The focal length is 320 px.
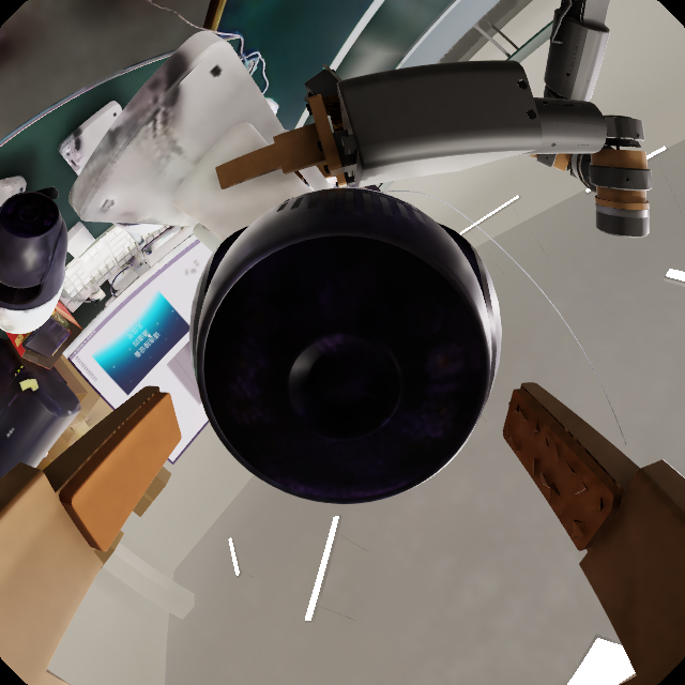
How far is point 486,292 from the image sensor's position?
77mm

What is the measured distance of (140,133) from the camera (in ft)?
0.313

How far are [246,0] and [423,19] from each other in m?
0.751

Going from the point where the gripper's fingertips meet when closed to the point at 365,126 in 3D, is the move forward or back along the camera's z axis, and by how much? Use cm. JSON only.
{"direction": "forward", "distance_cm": 4.8}

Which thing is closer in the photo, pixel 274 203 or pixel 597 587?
pixel 597 587

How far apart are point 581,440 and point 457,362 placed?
3.3cm

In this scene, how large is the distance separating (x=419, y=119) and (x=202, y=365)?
12.3 centimetres

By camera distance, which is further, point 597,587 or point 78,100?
point 78,100

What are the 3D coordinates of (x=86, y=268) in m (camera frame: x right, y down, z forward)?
(-0.527, -0.153, 0.499)

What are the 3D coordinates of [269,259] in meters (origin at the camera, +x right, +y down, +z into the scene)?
(-0.015, -0.017, 0.063)

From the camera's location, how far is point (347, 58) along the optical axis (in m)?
0.642

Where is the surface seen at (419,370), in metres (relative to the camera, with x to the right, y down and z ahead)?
(0.017, 0.006, 0.068)

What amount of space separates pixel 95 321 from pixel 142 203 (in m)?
0.528

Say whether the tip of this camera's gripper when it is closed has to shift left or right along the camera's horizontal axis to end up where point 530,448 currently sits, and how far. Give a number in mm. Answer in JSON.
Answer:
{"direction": "right", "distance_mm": 37}

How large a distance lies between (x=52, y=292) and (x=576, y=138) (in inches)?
19.10

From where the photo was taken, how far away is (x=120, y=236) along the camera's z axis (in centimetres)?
53.2

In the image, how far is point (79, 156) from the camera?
0.932 ft

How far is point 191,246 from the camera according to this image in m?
0.633

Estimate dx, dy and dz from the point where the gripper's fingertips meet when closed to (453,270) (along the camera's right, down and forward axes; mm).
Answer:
(24, -31, 1)

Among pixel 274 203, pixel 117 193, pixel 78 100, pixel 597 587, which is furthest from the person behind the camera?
pixel 78 100

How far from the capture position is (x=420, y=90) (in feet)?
0.336

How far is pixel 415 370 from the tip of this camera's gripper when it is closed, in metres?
0.020

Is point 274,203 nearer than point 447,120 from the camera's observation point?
No

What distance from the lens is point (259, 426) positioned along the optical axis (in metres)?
0.073

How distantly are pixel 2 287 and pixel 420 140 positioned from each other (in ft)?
1.323

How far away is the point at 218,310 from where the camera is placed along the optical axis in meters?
0.066

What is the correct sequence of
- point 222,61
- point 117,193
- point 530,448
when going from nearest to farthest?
point 530,448
point 222,61
point 117,193
